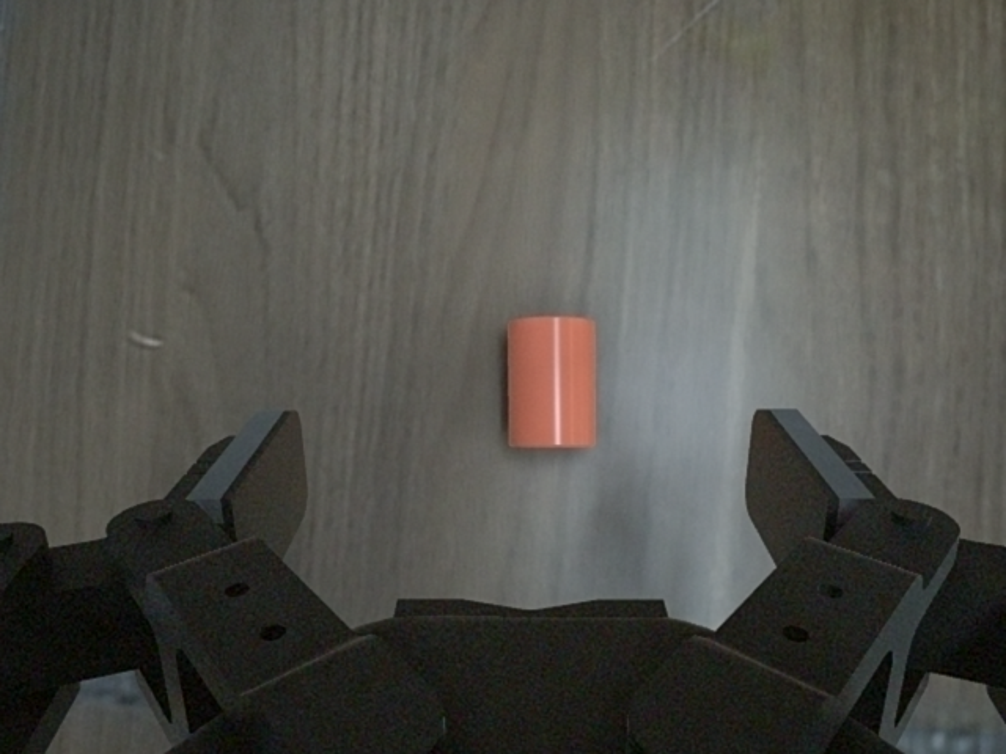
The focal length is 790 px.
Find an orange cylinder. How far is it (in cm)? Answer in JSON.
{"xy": [557, 343], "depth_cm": 21.6}
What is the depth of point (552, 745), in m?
0.070
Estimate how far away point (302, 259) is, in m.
0.245
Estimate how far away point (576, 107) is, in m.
0.246
